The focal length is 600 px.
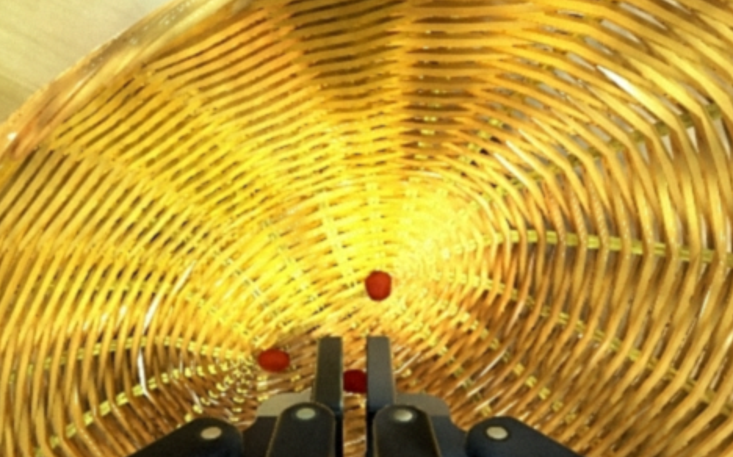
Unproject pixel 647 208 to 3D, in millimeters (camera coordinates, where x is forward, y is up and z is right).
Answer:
(150, 4, 68)

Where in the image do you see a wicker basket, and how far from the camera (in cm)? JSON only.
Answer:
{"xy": [367, 13], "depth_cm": 12.2}

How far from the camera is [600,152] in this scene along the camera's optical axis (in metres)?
0.149

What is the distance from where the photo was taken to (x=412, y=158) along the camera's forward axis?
0.173 metres

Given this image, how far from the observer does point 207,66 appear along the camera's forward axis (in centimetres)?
12.4

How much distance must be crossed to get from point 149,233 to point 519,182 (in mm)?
102

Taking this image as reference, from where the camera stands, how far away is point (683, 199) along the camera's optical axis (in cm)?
14.2

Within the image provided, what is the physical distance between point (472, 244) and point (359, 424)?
0.071 metres

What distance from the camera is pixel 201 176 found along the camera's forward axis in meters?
0.158

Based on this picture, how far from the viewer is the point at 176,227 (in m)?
0.168

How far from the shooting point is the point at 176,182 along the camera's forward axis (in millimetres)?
155

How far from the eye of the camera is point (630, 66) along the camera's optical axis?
0.130 metres

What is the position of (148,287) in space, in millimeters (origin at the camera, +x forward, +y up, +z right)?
(177, -18, -65)
